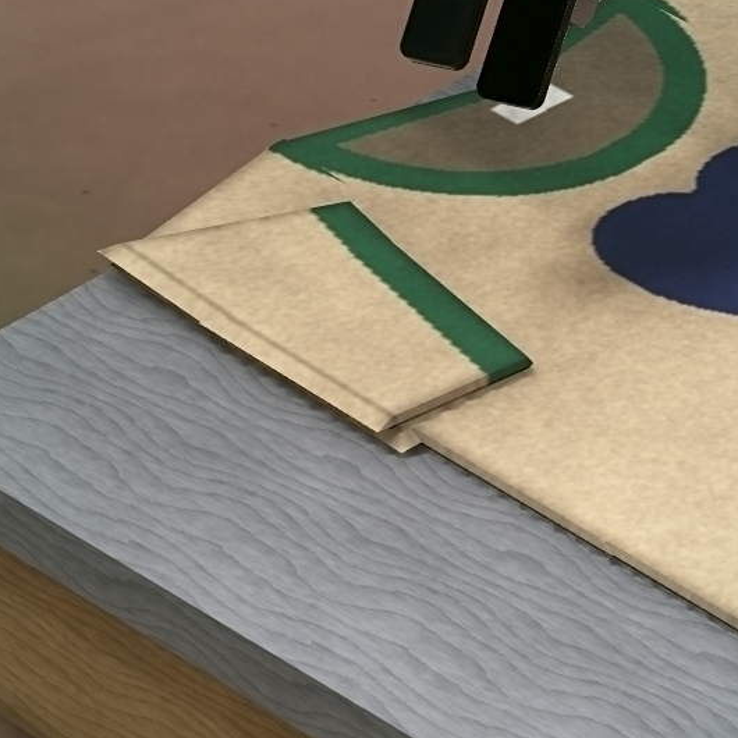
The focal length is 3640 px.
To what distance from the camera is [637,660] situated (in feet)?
3.038

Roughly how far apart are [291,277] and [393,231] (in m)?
0.044

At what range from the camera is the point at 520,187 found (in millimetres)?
1104

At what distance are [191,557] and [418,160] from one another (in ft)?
0.670

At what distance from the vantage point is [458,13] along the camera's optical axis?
1.014m

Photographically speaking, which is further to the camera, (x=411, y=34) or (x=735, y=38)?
(x=735, y=38)

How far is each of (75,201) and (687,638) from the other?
0.431 meters

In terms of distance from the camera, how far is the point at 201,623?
0.941m

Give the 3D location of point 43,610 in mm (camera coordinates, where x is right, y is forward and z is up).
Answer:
(-92, 1028, -68)

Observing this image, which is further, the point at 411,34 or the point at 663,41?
the point at 663,41

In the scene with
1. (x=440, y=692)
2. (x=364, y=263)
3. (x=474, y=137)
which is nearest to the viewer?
(x=440, y=692)

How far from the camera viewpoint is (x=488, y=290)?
105.7 cm

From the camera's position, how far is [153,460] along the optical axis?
992mm

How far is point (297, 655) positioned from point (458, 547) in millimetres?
62

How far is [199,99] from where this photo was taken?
4.469 feet

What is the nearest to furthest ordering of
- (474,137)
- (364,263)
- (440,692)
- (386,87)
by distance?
(440,692) < (364,263) < (474,137) < (386,87)

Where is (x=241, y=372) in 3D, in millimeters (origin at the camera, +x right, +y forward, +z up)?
(-36, 1027, -1)

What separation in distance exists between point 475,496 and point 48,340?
0.139 meters

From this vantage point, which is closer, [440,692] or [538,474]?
[440,692]

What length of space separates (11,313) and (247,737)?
0.295m

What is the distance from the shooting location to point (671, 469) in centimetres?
98.6

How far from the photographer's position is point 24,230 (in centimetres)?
128.5

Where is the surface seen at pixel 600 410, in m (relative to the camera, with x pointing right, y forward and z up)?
(0.064, 1.009, -0.011)
